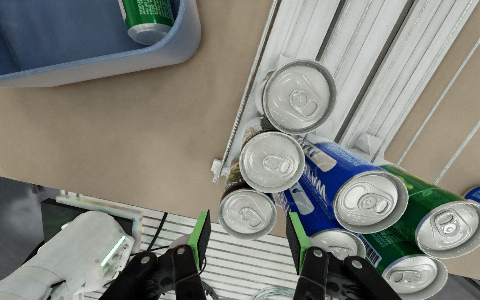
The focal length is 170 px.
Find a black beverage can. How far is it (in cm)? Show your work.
Position in the image: (275, 172)
Edge pixels: (241, 141), (298, 179)
Apparent size = sqrt((298 - 241)^2 + (179 - 141)^2) = 69 px
Actual size: about 5.8 cm
Depth = focal length * actual size / apparent size = 170 * 5.8 / 69 = 14.3 cm
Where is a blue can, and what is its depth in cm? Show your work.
Position in the image: (375, 191)
Edge pixels: (334, 216), (364, 158)
Apparent size = sqrt((364 - 334)^2 + (216 - 158)^2) = 65 px
Actual size: about 5.2 cm
Depth = focal length * actual size / apparent size = 170 * 5.2 / 65 = 13.6 cm
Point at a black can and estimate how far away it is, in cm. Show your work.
Position in the image: (293, 93)
Edge pixels: (274, 71), (325, 122)
Apparent size = sqrt((325 - 274)^2 + (122 - 71)^2) = 72 px
Actual size: about 5.2 cm
Depth = focal length * actual size / apparent size = 170 * 5.2 / 72 = 12.3 cm
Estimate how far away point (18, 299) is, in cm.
27.4
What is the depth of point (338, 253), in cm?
14.0
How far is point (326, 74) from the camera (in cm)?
12.0
